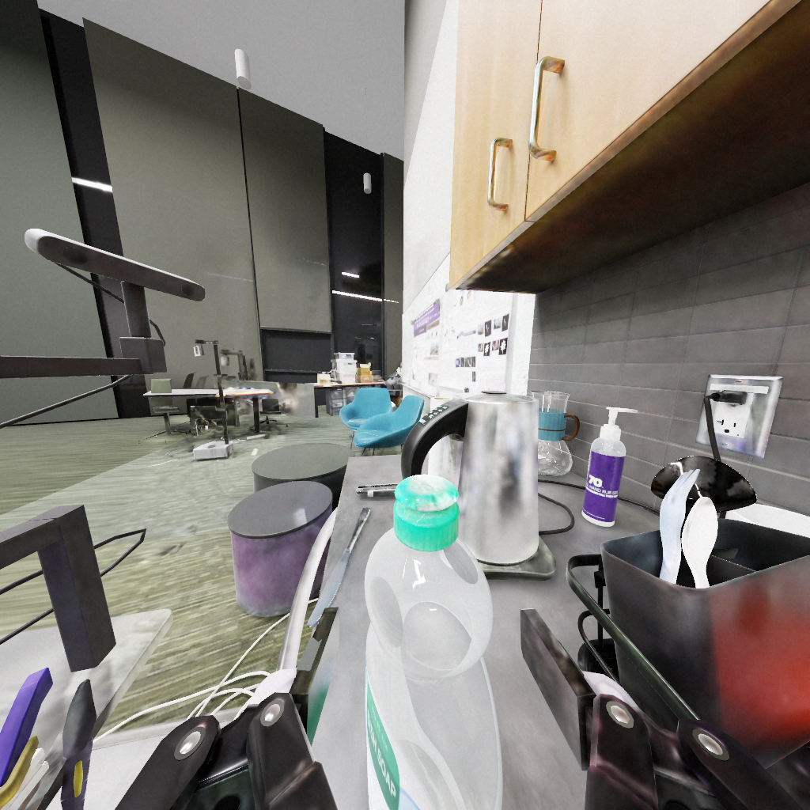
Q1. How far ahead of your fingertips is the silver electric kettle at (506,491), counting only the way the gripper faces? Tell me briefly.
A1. 18.4 cm along the approach axis.

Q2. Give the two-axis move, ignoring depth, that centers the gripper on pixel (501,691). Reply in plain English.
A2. 7.3 cm to the right and 14.0 cm down to line up with pixel (501,691).

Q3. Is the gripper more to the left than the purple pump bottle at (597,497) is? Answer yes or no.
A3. yes

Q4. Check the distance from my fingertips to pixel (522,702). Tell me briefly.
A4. Estimated at 18.8 cm.

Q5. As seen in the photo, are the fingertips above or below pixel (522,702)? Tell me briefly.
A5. The fingertips appear above pixel (522,702) in the photo.

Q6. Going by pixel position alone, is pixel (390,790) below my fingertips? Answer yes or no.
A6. Yes.

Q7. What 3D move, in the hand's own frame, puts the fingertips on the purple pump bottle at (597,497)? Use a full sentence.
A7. Move the gripper 32.9 cm to the right, 3.7 cm down and 30.0 cm forward.

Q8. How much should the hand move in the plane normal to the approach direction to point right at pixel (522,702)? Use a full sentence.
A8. Move the gripper 8.8 cm to the right and 14.1 cm down.

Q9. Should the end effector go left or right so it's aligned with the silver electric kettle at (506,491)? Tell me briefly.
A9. Right, I think.

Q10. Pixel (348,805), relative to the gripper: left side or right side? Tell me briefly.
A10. Left, no doubt.

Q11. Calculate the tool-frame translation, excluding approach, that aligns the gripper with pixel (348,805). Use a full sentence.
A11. The gripper should go 4.8 cm to the left and 15.2 cm down.

